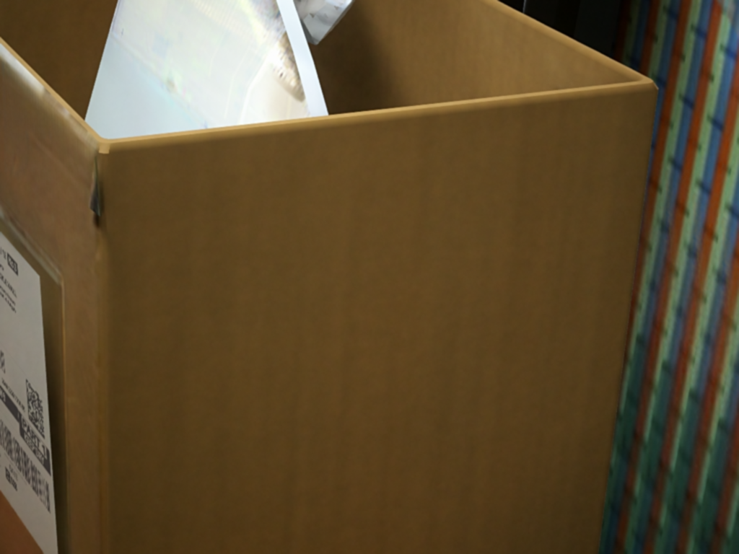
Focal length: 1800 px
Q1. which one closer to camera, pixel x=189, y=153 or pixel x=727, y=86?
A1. Looks like pixel x=189, y=153.

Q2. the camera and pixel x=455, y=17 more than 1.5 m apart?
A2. no

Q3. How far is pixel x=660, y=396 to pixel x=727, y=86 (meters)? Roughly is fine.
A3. Best guess: 0.22 m.

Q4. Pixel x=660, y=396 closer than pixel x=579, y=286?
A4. no

